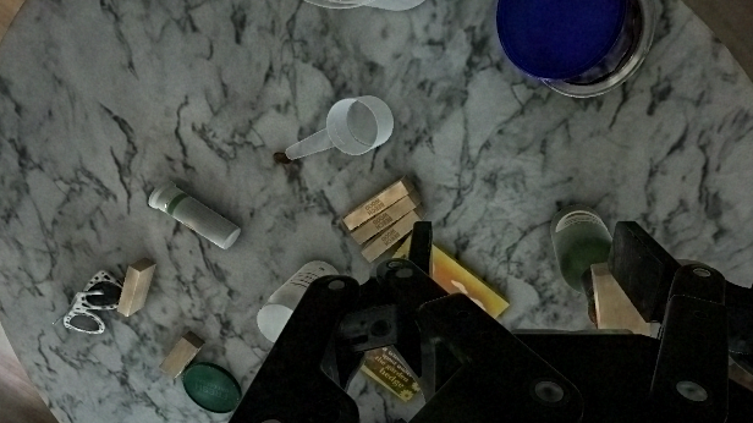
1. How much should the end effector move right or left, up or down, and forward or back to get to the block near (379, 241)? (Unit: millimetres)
93 mm to the left, 113 mm down and 221 mm forward
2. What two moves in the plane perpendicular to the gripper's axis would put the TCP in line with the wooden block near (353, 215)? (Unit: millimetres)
117 mm to the left and 87 mm down
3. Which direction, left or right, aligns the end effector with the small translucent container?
left
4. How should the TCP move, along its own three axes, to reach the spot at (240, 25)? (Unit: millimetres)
218 mm to the left, 80 mm up and 283 mm forward
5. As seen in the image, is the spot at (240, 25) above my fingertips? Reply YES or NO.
YES
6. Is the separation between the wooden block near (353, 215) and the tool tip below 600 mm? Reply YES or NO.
YES
